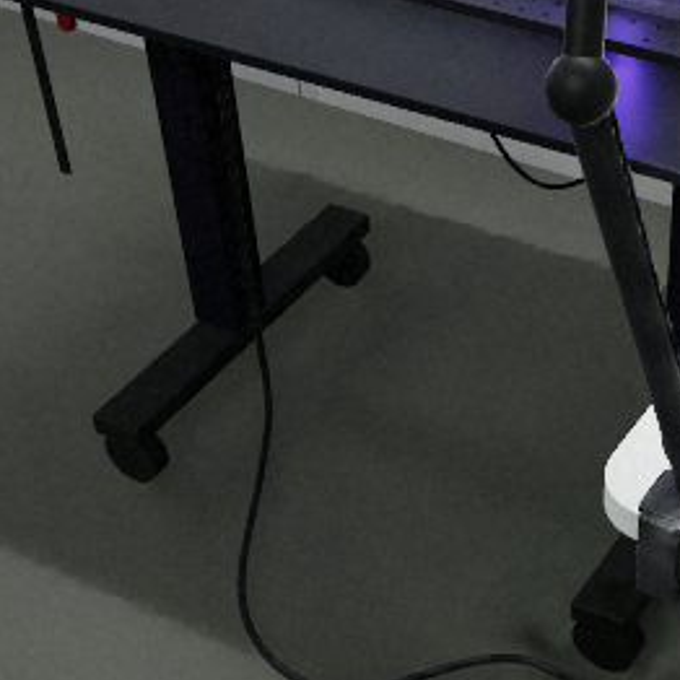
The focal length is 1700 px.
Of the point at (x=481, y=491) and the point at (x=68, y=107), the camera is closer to the point at (x=481, y=491).
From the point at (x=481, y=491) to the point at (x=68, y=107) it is 1.19 meters.
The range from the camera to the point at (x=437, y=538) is 2.09 meters.
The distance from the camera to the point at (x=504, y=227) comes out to 2.61 meters.
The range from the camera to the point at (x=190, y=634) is 2.00 meters.
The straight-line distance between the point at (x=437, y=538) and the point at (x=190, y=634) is 0.33 meters.
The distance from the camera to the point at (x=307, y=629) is 1.99 meters.
